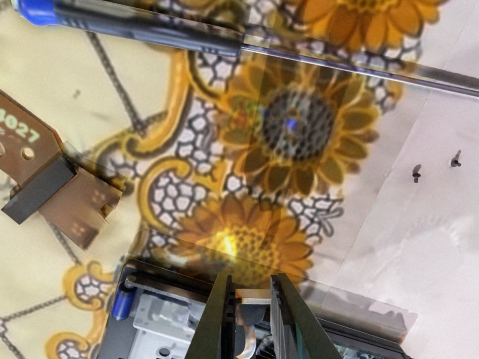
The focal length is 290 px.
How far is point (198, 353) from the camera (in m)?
0.072
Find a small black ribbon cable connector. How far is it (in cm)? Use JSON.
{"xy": [250, 315], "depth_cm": 13.5}
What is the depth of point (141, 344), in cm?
16.6
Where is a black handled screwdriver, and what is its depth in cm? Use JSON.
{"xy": [173, 29], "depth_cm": 12.3}
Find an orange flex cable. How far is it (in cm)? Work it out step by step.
Location: (81, 204)
Edges: (8, 216), (61, 150)
Size in the image = sqrt((61 - 8)^2 + (216 - 150)^2) = 85 px
Physical size: about 4.6 cm
Depth = focal length * physical size / size in the image = 290 * 4.6 / 85 = 15.7 cm
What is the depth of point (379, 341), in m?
0.176
